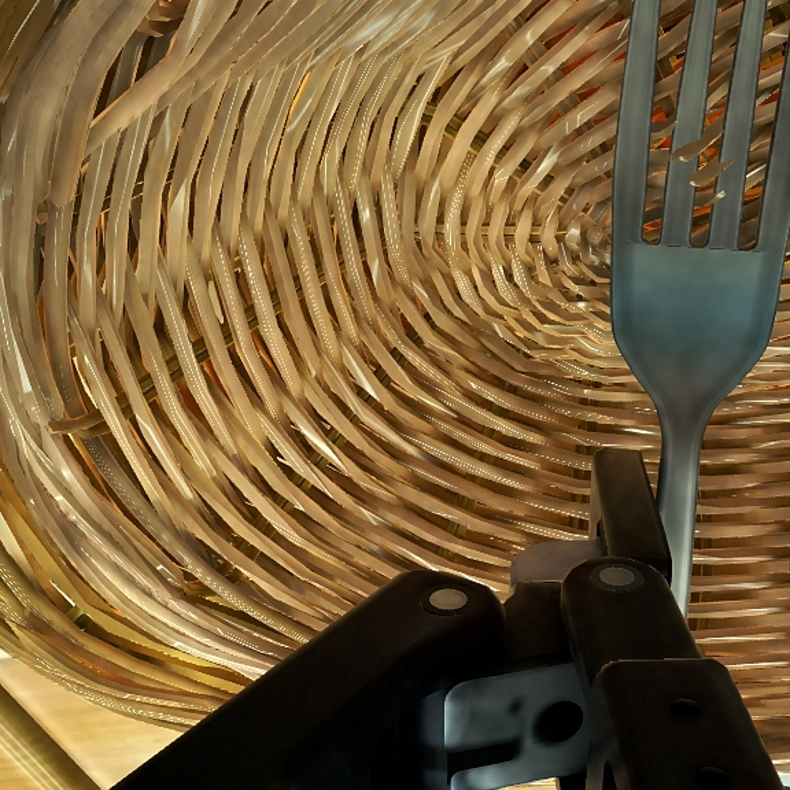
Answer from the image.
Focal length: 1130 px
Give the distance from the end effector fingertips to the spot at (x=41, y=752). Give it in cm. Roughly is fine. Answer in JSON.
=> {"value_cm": 23}
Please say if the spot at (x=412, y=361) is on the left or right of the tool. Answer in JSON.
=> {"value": "left"}
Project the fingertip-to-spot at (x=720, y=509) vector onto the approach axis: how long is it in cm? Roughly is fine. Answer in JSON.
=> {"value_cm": 2}
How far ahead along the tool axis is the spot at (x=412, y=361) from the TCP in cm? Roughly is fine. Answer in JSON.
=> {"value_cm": 2}
